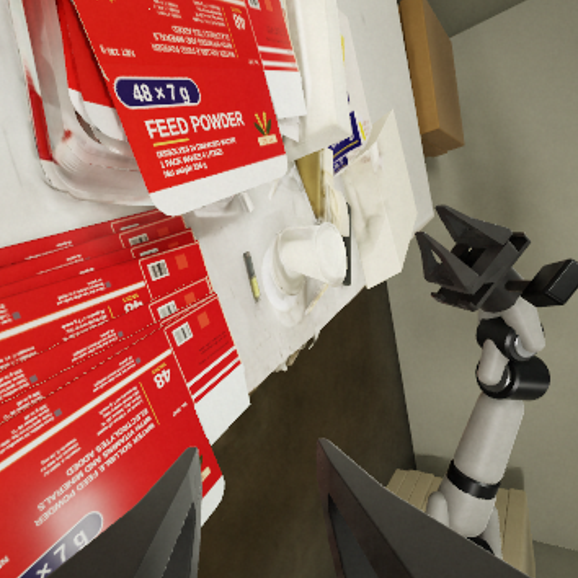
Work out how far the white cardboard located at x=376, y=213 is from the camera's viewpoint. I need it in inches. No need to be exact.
33

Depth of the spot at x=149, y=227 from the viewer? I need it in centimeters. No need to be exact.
38

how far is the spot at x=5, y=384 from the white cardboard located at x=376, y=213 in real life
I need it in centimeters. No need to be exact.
73

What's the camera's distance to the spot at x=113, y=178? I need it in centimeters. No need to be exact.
34

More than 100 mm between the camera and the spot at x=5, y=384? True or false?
true

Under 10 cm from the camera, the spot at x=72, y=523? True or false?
false

